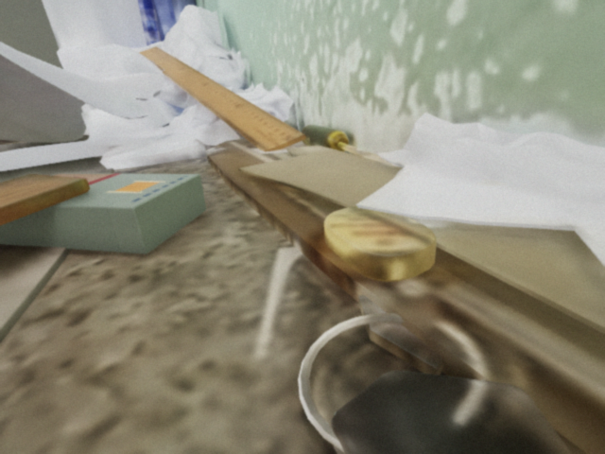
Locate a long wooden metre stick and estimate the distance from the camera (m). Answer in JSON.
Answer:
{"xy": [271, 138], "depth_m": 0.272}

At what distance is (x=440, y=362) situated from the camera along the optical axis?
0.063m

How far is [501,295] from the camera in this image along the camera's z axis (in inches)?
2.96

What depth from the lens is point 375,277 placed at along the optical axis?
83 millimetres

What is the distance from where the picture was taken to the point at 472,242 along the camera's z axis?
84 millimetres

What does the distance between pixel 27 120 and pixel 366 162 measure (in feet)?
1.485

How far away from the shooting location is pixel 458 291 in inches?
3.06

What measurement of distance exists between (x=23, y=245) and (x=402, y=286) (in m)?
0.150

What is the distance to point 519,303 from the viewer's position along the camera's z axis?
0.072m

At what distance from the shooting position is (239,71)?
518 mm

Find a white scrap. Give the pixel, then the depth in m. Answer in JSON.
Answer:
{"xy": [437, 164], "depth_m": 0.138}

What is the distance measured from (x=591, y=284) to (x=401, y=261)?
0.036m

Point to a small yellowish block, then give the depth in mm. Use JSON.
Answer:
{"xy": [379, 242], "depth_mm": 85}

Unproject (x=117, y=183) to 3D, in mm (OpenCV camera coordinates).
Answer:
(-83, -19, 146)

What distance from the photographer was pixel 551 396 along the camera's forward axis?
51 mm

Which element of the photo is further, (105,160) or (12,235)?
(105,160)

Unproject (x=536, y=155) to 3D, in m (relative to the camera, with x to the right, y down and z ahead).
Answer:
(0.077, -0.024, 0.108)

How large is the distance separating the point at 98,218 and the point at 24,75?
30.4 centimetres

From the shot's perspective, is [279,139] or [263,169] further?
[279,139]

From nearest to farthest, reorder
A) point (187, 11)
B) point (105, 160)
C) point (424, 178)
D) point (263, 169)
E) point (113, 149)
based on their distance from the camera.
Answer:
point (424, 178), point (263, 169), point (105, 160), point (113, 149), point (187, 11)
